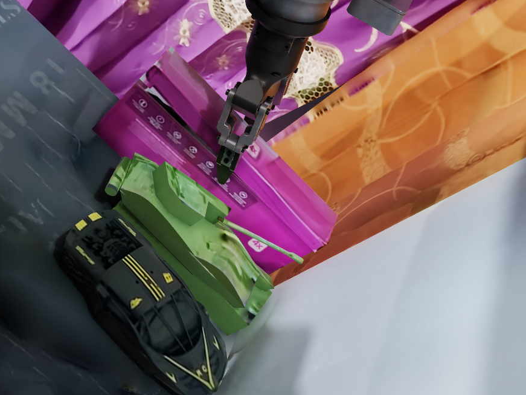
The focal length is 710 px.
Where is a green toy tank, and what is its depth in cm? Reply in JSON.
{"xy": [224, 287], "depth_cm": 71.0}
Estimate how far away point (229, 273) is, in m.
0.709
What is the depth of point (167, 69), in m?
0.683
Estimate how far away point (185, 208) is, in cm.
68.5
